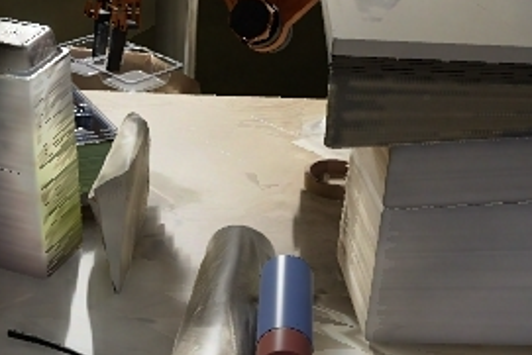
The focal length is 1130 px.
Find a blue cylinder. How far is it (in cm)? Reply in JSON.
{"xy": [283, 342], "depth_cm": 104.7}
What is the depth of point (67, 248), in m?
1.389
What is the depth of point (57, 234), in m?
1.359
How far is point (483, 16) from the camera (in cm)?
114.5
